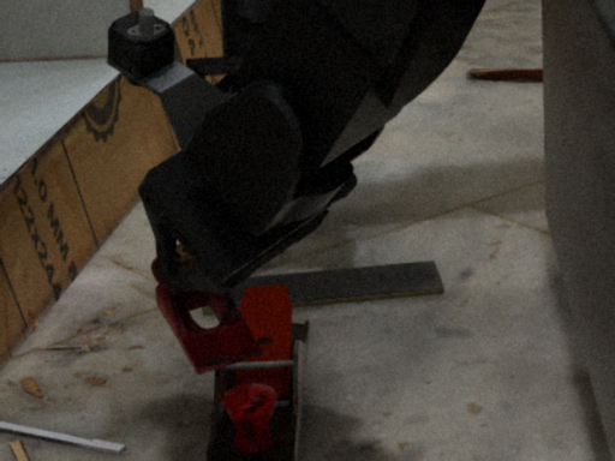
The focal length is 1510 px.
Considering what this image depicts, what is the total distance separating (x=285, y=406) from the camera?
88.4 centimetres

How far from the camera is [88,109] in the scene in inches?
45.17

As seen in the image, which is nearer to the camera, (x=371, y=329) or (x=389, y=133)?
(x=371, y=329)

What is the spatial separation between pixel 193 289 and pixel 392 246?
344 mm

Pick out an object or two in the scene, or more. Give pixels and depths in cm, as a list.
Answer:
- wooden stick (484, 72): 152.2 cm
- white thin stick (7, 427): 88.6 cm
- red lever cap (234, 331): 81.0 cm
- wood chip (33, 387): 93.7 cm

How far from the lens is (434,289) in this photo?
3.373ft

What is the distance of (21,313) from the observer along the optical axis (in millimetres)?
1002

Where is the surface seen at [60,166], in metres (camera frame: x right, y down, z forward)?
(-0.178, -0.046, 1.084)

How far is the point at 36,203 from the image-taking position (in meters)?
1.03

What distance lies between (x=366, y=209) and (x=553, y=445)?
0.41m

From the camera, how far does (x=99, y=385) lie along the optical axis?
93.7 cm

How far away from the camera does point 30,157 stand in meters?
1.03

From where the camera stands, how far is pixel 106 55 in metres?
1.27

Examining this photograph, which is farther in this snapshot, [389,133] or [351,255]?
[389,133]

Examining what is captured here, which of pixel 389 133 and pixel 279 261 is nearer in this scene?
pixel 279 261

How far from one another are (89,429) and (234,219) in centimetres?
21.3

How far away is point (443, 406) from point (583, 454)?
0.315 feet

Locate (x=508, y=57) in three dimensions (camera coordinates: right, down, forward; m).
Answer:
(0.214, -0.185, 1.604)
